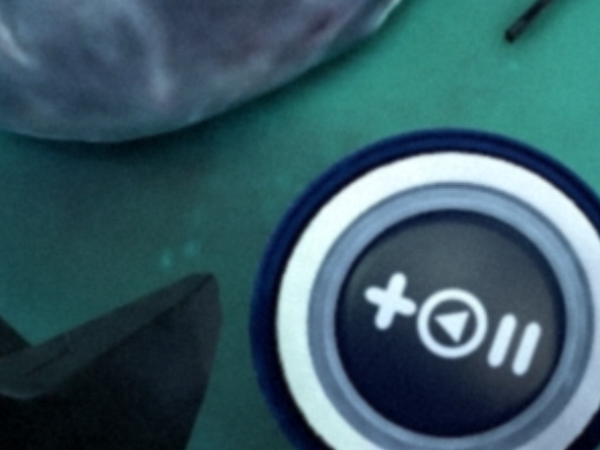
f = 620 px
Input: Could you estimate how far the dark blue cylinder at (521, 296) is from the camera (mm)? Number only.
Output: 119
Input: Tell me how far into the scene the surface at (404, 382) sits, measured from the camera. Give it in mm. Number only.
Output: 121
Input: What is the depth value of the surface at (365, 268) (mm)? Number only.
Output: 125
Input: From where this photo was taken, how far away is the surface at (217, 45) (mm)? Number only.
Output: 193
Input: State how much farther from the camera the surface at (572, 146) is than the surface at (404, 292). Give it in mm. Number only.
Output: 92
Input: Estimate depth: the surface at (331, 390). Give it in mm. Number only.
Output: 125
